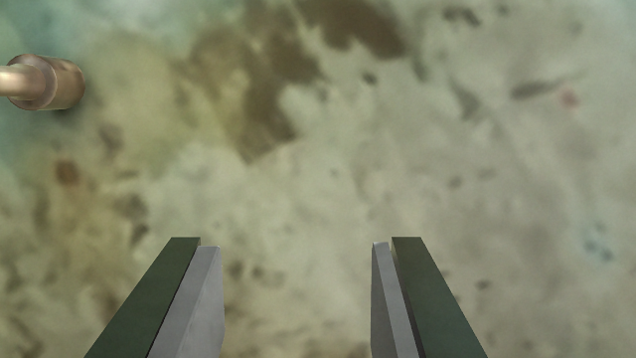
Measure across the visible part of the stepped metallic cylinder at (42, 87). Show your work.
Actual size ≈ 1.3 cm
Opposite edges: (42, 55), (42, 110)
Size in the image = 110 − 55 = 55 px
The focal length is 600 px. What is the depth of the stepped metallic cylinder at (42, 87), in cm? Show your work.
Distance from the camera = focal length × actual size / size in the image = 600 × 1.3 / 55 = 14.2 cm
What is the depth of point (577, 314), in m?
0.17
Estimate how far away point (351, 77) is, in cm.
16.1
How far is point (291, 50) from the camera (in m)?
0.16
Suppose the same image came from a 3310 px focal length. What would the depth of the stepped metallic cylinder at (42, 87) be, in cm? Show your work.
Distance from the camera = focal length × actual size / size in the image = 3310 × 1.3 / 55 = 78.2 cm
